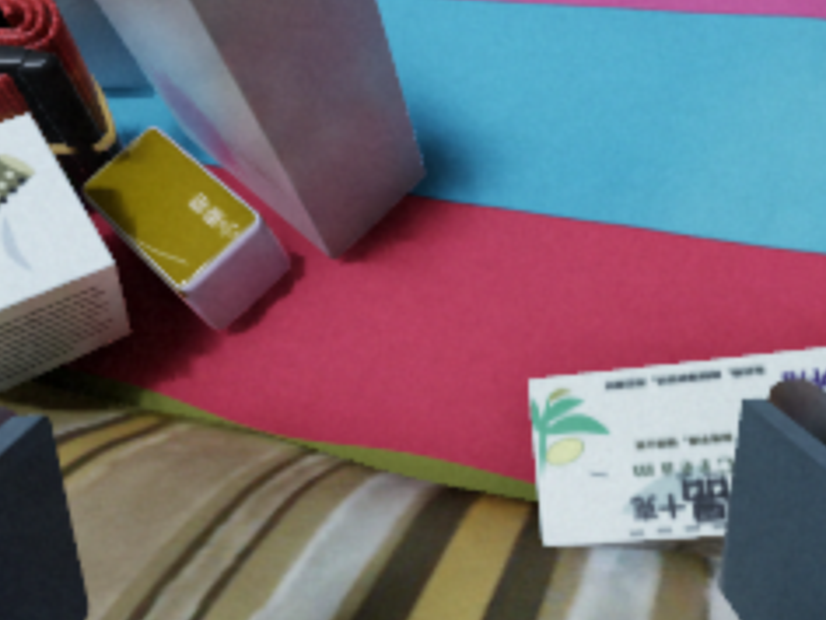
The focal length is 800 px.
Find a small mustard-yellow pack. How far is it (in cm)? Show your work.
Location: (218, 225)
Opposite edges: (119, 154), (262, 297)
Span in pixels = sqrt((262 - 119)^2 + (297 - 154)^2) = 202 px
Actual span ≈ 5.0 cm
Depth = focal length * actual span / span in pixels = 800 * 5.0 / 202 = 19.8 cm
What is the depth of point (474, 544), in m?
0.140
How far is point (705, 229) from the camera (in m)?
0.181
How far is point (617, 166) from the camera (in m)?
0.191
